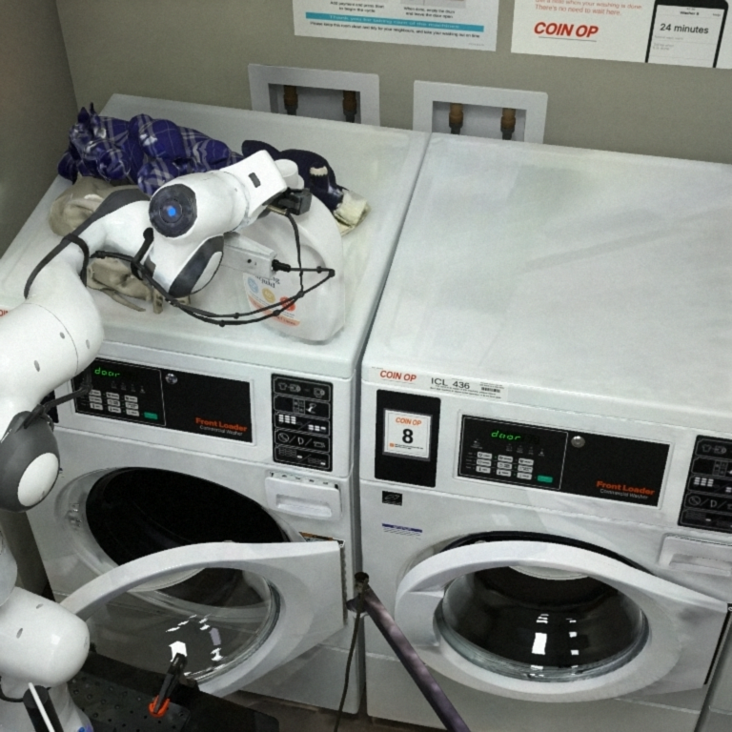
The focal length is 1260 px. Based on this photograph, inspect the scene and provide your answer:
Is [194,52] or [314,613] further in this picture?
[194,52]

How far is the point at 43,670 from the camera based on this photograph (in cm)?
163.7

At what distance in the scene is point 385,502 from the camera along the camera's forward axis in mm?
2233

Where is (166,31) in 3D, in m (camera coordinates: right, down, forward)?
(-0.413, -0.690, 2.596)

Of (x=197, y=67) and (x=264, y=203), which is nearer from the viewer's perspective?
(x=264, y=203)

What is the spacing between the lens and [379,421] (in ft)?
6.942

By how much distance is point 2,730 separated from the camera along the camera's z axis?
1824 mm

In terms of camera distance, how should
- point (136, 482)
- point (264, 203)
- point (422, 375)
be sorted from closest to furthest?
point (264, 203) < point (422, 375) < point (136, 482)

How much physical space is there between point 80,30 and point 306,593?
49.60 inches

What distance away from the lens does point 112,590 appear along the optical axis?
2.161 meters

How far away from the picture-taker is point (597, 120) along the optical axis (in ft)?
8.395

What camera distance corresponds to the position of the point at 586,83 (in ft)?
8.210

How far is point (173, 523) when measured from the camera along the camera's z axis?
111.95 inches

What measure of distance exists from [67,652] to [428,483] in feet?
2.446

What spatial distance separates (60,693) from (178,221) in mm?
709

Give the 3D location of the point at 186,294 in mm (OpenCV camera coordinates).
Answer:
(-247, -98, 1726)

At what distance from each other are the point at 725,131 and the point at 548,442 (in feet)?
2.829

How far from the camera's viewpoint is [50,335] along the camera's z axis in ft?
4.907

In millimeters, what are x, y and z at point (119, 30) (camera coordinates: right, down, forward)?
(-512, -699, 2613)

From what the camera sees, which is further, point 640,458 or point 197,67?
point 197,67

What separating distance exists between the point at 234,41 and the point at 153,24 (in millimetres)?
172

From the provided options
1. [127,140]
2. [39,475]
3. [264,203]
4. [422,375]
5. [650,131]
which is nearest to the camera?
[39,475]

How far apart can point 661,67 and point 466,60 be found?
0.382m
